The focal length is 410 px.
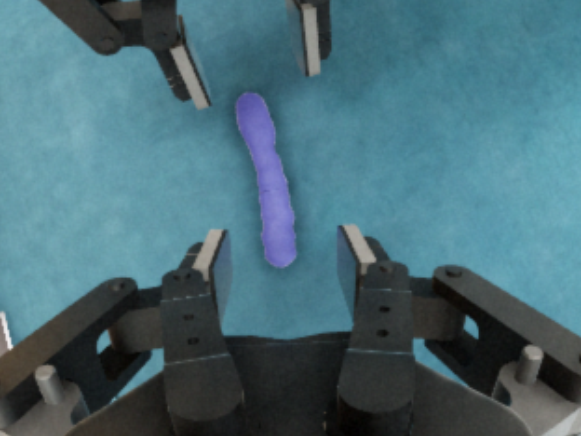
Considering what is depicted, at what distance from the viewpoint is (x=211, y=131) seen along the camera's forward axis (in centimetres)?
23.1

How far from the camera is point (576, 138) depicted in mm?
237

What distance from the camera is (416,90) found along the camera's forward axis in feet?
0.776

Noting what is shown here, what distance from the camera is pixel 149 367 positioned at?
218 millimetres

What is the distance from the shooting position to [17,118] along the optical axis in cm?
22.9

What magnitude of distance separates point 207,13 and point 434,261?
0.210 meters

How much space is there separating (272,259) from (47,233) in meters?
0.143

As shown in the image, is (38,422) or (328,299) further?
(328,299)

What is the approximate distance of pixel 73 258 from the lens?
22.2cm

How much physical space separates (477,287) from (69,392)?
102mm

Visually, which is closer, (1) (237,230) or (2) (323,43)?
(2) (323,43)

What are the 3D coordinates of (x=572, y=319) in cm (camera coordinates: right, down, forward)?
(19.2, 7.2, 22.7)

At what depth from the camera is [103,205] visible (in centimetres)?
22.6

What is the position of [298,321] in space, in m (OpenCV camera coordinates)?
(0.005, 0.058, 0.223)

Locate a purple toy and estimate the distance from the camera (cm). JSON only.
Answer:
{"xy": [248, 114], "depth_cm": 21.5}

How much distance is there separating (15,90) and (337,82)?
0.727 feet

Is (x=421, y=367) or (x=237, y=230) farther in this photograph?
(x=237, y=230)

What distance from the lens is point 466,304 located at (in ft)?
0.311
